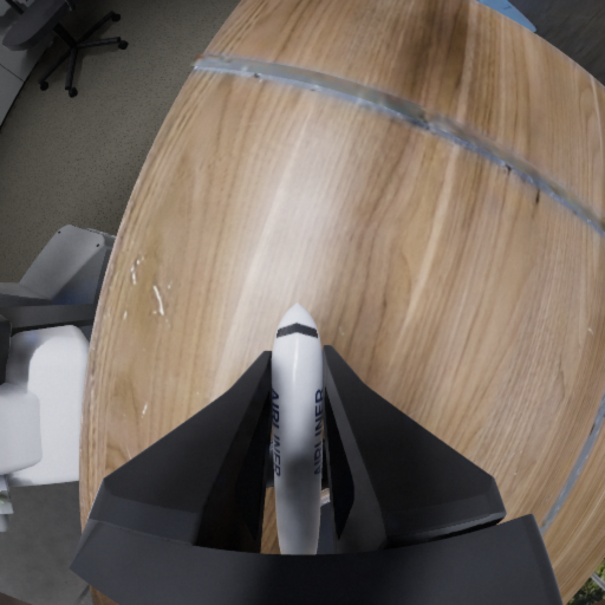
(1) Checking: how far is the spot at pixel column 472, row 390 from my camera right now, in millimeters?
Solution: 195 millimeters
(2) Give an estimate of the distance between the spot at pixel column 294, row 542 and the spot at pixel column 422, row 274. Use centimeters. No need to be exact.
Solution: 17 centimeters
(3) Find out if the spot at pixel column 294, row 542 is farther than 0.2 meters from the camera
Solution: no
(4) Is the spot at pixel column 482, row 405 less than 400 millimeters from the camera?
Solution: yes
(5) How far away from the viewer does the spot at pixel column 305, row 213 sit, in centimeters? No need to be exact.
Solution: 20 centimeters
